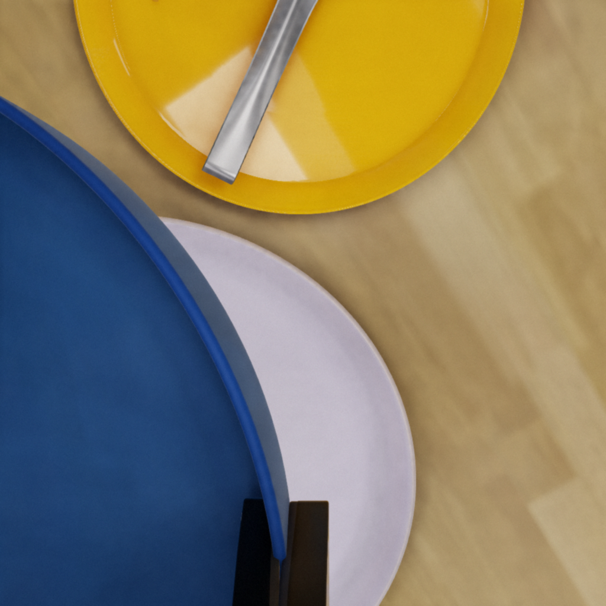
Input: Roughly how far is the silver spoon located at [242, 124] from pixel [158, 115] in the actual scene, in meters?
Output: 0.041
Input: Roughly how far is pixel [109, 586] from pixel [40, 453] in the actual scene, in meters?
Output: 0.031
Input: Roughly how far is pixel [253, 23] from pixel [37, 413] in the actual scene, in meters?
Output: 0.196
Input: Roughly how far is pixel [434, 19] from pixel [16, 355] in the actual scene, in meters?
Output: 0.219
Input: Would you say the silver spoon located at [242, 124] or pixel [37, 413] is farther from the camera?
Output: silver spoon located at [242, 124]
